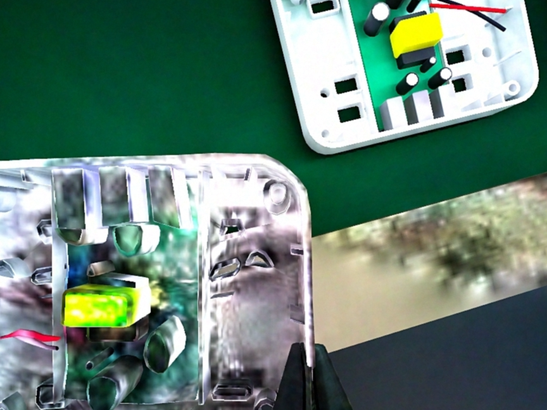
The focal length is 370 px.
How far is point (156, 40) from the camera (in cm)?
16.7
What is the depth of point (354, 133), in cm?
16.9
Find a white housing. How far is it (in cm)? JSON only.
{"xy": [388, 97], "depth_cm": 16.2}
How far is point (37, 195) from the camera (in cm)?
11.1
